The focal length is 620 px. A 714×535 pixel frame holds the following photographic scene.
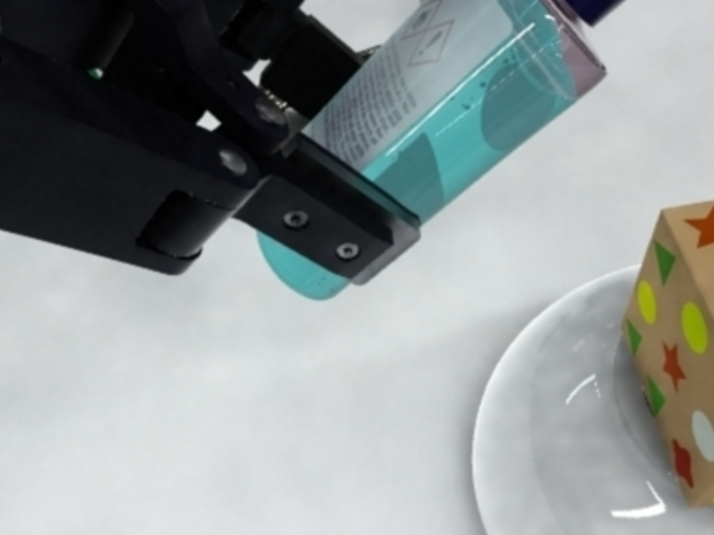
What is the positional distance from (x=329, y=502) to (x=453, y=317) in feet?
0.330

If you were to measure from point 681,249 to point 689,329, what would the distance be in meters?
0.018

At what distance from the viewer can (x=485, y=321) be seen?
0.288m

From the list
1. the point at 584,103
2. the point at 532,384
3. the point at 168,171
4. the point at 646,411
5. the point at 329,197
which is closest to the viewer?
the point at 168,171

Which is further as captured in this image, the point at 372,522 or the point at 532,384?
the point at 372,522

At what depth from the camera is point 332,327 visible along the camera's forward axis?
29.9 centimetres

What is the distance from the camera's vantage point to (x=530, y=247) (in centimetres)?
30.7

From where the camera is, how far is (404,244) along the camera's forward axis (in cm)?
14.0

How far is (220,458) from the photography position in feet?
0.885

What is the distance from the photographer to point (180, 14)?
105 millimetres

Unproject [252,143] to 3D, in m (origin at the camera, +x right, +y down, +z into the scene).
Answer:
(-0.019, -0.022, 0.112)

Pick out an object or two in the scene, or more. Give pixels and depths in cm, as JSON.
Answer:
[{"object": "turquoise bottle", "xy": [434, 138], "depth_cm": 13.0}]

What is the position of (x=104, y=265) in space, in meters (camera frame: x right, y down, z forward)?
(-0.145, -0.001, 0.348)

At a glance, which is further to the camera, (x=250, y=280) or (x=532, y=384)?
(x=250, y=280)

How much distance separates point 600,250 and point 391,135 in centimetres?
19.8

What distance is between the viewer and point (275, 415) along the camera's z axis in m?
0.278

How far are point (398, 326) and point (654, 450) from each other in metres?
0.143

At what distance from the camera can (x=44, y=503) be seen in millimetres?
270
